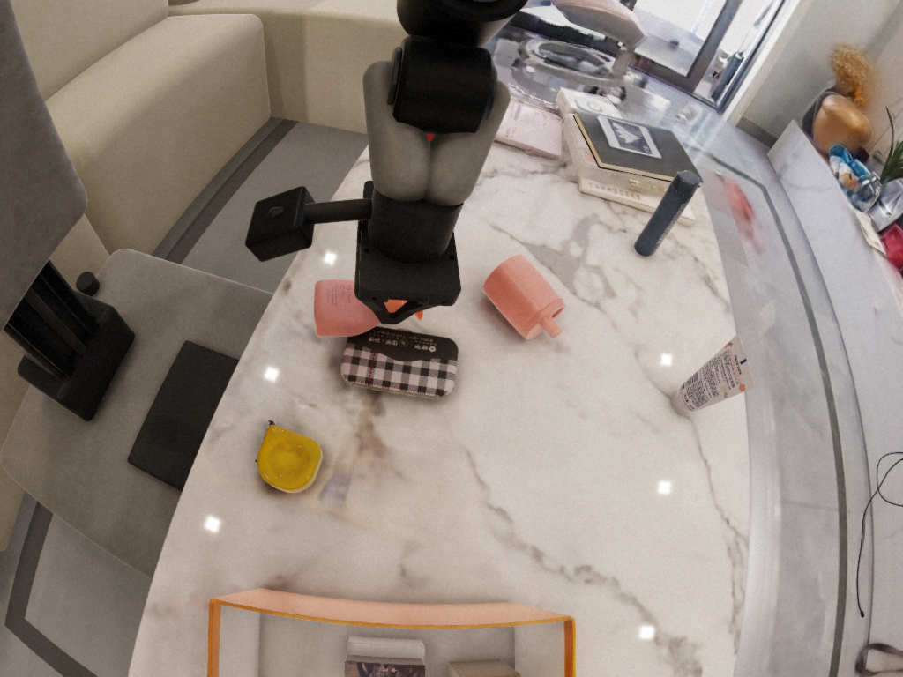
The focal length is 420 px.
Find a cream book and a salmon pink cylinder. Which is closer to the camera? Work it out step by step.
Cream book: at (624, 199), depth ≈ 56.0 cm
Salmon pink cylinder: at (534, 309), depth ≈ 38.5 cm
Compare the depths: 38.5 < 56.0
Closer to the camera: salmon pink cylinder
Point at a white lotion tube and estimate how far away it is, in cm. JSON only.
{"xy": [712, 389], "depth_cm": 36.3}
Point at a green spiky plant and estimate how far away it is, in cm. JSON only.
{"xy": [895, 173], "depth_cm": 90.8}
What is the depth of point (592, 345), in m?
0.435
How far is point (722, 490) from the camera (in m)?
0.374
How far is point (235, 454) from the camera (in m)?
0.317
